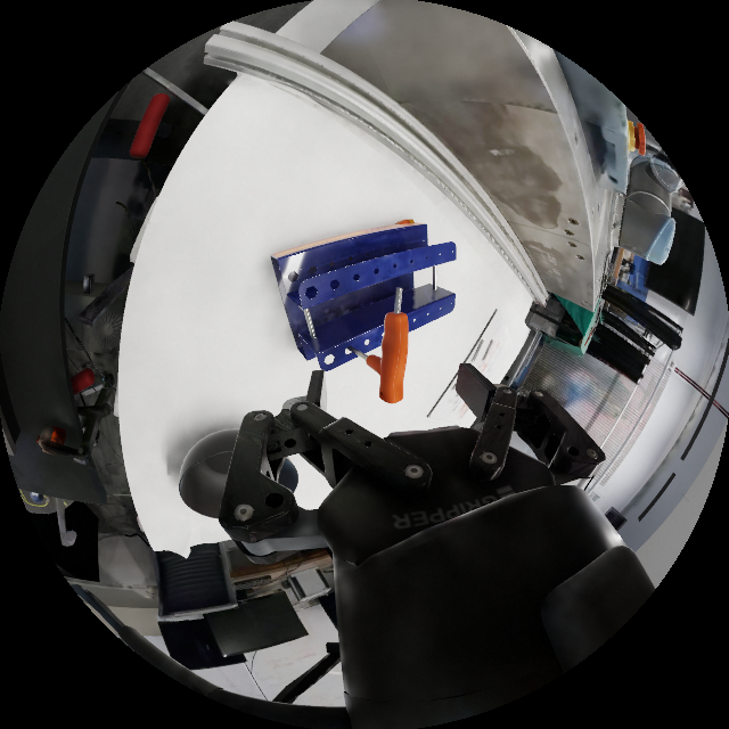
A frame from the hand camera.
Left or right: which way must the jaws travel to line up with the spot at pixel (x=206, y=234)?
Answer:
left
Gripper needs to face the spot at pixel (x=213, y=416). What's the shift across and up/down, in cm?
Answer:
20.4 to the left, 10.5 down
Sideways adjustment for the spot at pixel (x=162, y=361), in cm?
Answer:
22.8 to the left
